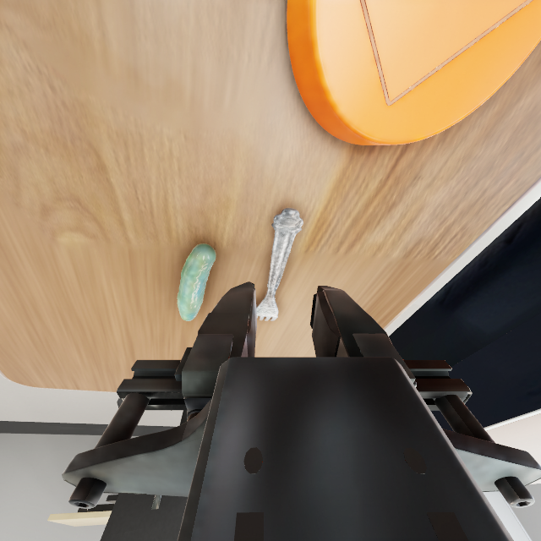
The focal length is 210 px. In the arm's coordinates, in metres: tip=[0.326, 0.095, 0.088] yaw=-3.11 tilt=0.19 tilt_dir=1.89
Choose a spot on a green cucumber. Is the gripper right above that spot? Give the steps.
Green cucumber: at (188, 285)
Spot straight below the gripper: (275, 245)
Error right in the picture ≈ -0.061 m
Error up in the picture ≈ -0.021 m
Picture right, in the arm's axes = (cos(yaw), sin(yaw)) = (cos(-3.11), sin(-3.11)) = (-1.000, -0.032)
Picture up, in the arm's axes = (-sin(yaw), cos(yaw)) = (0.032, -1.000)
Move = error right * picture right + error up * picture up = -0.061 * (-1.000, -0.032) + (-0.021) * (0.032, -1.000) = (0.060, 0.023) m
Target = tip + move = (0.326, 0.095) + (0.060, 0.023) = (0.386, 0.118) m
Length of the move = sqrt(0.060^2 + 0.023^2) = 0.064 m
Lined up (within 0.02 m)? 0.064 >= 0.02, so no
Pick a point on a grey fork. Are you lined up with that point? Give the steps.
Grey fork: at (283, 230)
Spot straight below the gripper: (275, 245)
Error right in the picture ≈ 0.005 m
Error up in the picture ≈ 0.012 m
Picture right, in the arm's axes = (cos(yaw), sin(yaw)) = (cos(-3.11), sin(-3.11)) = (-1.000, -0.032)
Picture up, in the arm's axes = (-sin(yaw), cos(yaw)) = (0.032, -1.000)
Move = error right * picture right + error up * picture up = 0.005 * (-1.000, -0.032) + 0.012 * (0.032, -1.000) = (-0.005, -0.012) m
Target = tip + move = (0.326, 0.095) + (-0.005, -0.012) = (0.321, 0.083) m
Length of the move = sqrt((-0.005)^2 + (-0.012)^2) = 0.013 m
Lined up (within 0.02 m)? 0.013 < 0.02, so yes
